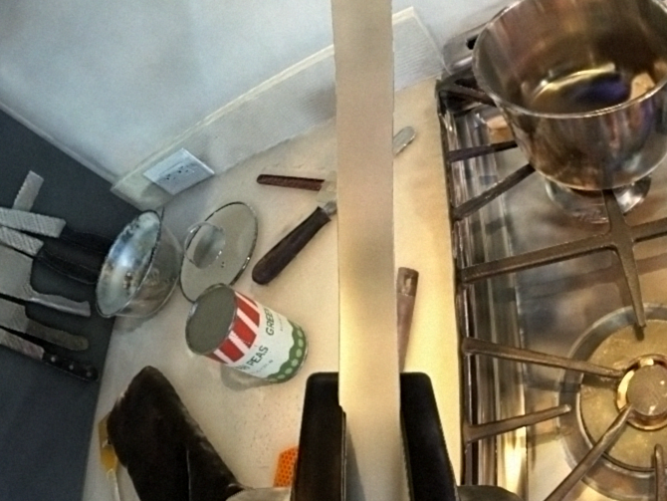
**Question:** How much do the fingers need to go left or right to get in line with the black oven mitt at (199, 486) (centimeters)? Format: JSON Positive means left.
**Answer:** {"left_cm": 16}

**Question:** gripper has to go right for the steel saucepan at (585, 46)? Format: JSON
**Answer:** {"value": true}

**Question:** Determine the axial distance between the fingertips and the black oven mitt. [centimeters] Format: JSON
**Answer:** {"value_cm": 20}

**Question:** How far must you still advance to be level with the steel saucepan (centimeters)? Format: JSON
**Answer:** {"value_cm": 34}

